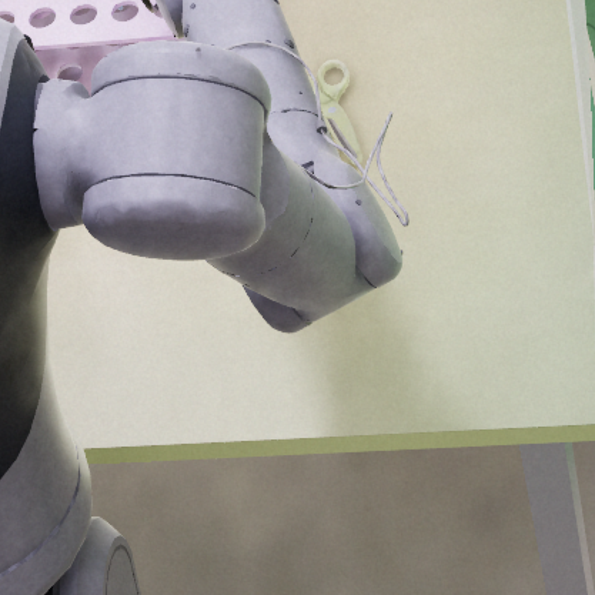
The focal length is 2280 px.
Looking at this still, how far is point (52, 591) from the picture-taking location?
1.719 m

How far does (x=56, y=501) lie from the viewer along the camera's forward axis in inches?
66.14

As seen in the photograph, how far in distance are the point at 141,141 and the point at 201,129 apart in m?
0.038

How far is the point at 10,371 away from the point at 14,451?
8.9 centimetres

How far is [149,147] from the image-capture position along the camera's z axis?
4.636ft

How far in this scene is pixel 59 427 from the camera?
1.679m

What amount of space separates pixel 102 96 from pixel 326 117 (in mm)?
700

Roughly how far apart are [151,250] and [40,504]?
28.7cm

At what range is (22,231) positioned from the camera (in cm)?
144.6

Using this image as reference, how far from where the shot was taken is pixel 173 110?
4.649 feet

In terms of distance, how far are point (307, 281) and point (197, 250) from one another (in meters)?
0.180

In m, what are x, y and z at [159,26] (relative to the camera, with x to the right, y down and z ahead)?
(-0.126, -0.246, 2.083)

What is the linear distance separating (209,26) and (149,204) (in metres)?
0.458

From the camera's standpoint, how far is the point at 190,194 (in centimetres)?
140.4

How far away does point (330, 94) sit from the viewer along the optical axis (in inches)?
84.20

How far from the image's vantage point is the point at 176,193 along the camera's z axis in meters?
1.403

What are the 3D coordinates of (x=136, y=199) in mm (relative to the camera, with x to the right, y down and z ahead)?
(-99, -60, 1405)

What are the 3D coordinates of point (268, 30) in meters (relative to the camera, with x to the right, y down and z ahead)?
(-0.023, -0.212, 1.821)
